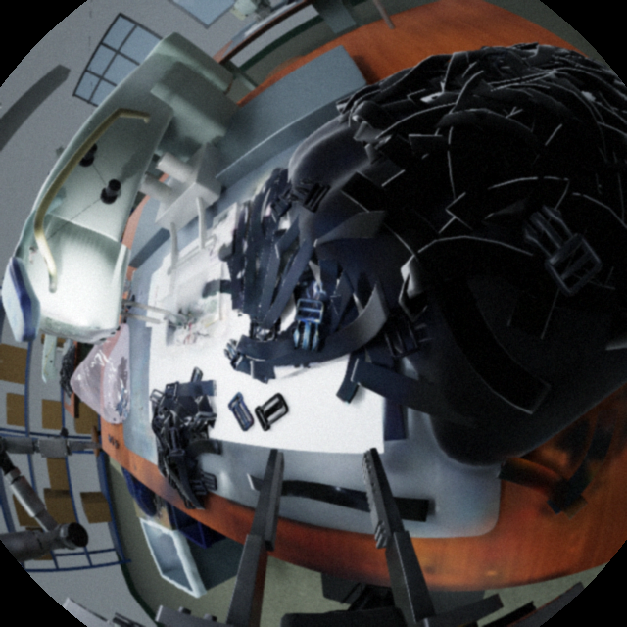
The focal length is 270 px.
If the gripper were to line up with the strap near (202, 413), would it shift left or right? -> left
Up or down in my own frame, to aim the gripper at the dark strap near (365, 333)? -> up
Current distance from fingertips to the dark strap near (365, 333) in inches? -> 3.6 inches
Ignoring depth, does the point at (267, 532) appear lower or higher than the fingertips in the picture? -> lower
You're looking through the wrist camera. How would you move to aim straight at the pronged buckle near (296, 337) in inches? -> 0.8 inches left, 1.0 inches up
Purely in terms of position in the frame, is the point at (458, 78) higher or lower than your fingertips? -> higher
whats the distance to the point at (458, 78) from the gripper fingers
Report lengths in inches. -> 11.3 inches
